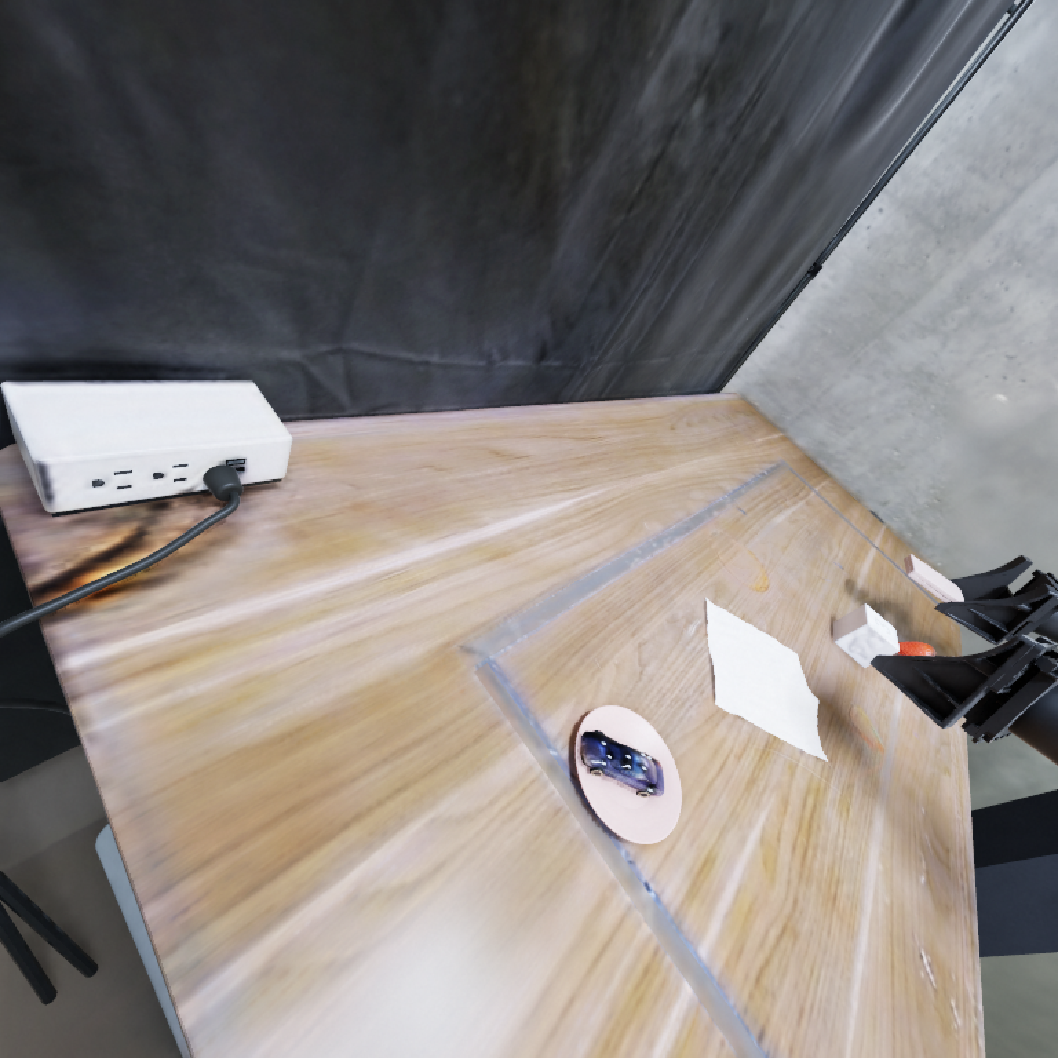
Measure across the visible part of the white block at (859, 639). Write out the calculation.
Physical span ≈ 7.3 cm
Edge pixels: (843, 649), (888, 623)
Apparent span = √((888 − 843)² + (649 − 623)²) = 52 px
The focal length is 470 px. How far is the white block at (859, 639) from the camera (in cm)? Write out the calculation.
Depth = focal length × physical span / apparent span = 470 × 7.3 / 52 = 66.0 cm
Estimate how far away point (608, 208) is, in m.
0.487
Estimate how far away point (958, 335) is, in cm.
105.2
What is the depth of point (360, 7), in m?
0.240
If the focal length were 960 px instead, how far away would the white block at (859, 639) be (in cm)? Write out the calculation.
Depth = focal length × physical span / apparent span = 960 × 7.3 / 52 = 134.8 cm
